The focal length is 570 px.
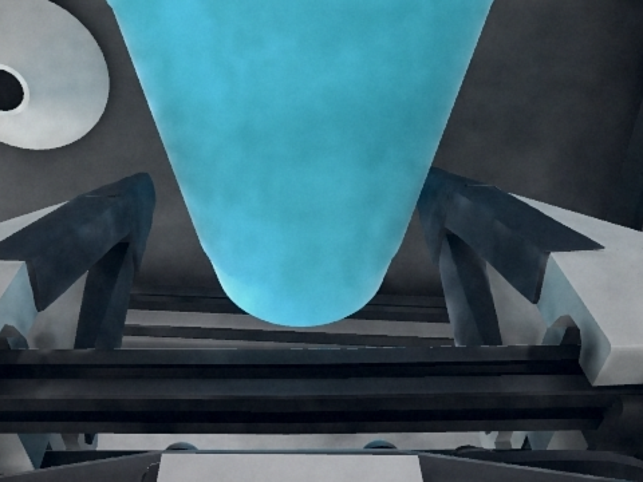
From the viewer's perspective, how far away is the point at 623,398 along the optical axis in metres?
0.087

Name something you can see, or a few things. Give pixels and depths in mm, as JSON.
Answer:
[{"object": "white funnel", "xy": [39, 32], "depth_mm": 172}]

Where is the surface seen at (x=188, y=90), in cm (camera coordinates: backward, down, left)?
(-10.8, -2.9, 2.6)

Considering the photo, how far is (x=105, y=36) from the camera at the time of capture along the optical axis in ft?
0.605

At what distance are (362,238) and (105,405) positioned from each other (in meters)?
0.077

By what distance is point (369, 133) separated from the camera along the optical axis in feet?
0.371

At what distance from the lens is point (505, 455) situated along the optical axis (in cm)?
7.8

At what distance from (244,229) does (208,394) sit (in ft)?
0.193

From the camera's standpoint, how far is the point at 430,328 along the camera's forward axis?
21.9cm

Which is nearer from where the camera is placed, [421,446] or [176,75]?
[176,75]

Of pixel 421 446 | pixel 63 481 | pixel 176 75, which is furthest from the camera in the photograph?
pixel 421 446

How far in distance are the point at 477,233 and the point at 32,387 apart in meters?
0.091

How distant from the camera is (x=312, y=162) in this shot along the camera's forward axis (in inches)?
4.56

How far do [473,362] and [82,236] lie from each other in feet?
0.254

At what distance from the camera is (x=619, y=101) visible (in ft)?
0.669

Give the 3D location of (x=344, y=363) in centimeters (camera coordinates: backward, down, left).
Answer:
(-9.0, 1.9, -0.4)

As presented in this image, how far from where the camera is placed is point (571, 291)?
0.090 meters

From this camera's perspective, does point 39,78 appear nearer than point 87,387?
No
